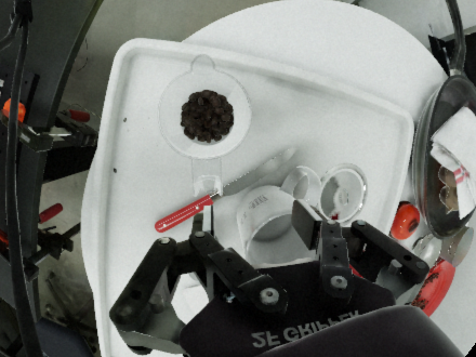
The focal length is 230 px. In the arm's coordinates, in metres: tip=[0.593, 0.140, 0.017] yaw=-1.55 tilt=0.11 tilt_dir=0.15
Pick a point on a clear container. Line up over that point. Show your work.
Clear container: pixel (201, 175)
Spot straight below the gripper: (237, 180)
Error right in the picture ≈ -0.041 m
Error up in the picture ≈ 0.022 m
Picture right, in the arm's axes = (cos(yaw), sin(yaw)) = (cos(-1.55), sin(-1.55)) = (0.021, -1.000)
Picture up, in the arm's axes = (-sin(yaw), cos(yaw)) = (1.000, 0.021)
Move = error right × picture right + error up × picture up = -0.041 × (0.021, -1.000) + 0.022 × (1.000, 0.021) = (0.021, 0.041) m
Goal = tip + move = (0.593, 0.140) + (0.021, 0.041) = (0.614, 0.181) m
Distance to move = √(0.021² + 0.041²) = 0.046 m
Lined up to begin with (within 0.02 m)? 0.046 ≥ 0.02, so no
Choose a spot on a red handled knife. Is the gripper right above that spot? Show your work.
Red handled knife: pixel (232, 187)
Spot straight below the gripper: (237, 180)
Error right in the picture ≈ -0.007 m
Error up in the picture ≈ -0.009 m
Picture right, in the arm's axes = (cos(yaw), sin(yaw)) = (cos(-1.55), sin(-1.55)) = (0.021, -1.000)
Picture up, in the arm's axes = (-sin(yaw), cos(yaw)) = (1.000, 0.021)
Move = error right × picture right + error up × picture up = -0.007 × (0.021, -1.000) + (-0.009) × (1.000, 0.021) = (-0.009, 0.007) m
Goal = tip + move = (0.593, 0.140) + (-0.009, 0.007) = (0.584, 0.147) m
Distance to move = √((-0.009)² + 0.007²) = 0.011 m
Lined up (within 0.02 m)? 0.011 < 0.02, so yes
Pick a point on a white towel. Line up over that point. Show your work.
White towel: pixel (459, 139)
Spot straight below the gripper: (237, 180)
Error right in the picture ≈ 0.422 m
Error up in the picture ≈ 0.049 m
Picture right, in the arm's axes = (cos(yaw), sin(yaw)) = (cos(-1.55), sin(-1.55)) = (0.021, -1.000)
Picture up, in the arm's axes = (-sin(yaw), cos(yaw)) = (1.000, 0.021)
Move = error right × picture right + error up × picture up = 0.422 × (0.021, -1.000) + 0.049 × (1.000, 0.021) = (0.058, -0.421) m
Goal = tip + move = (0.593, 0.140) + (0.058, -0.421) = (0.651, -0.281) m
Distance to move = √(0.058² + (-0.421)²) = 0.425 m
Lined up to begin with (within 0.02 m)? 0.425 ≥ 0.02, so no
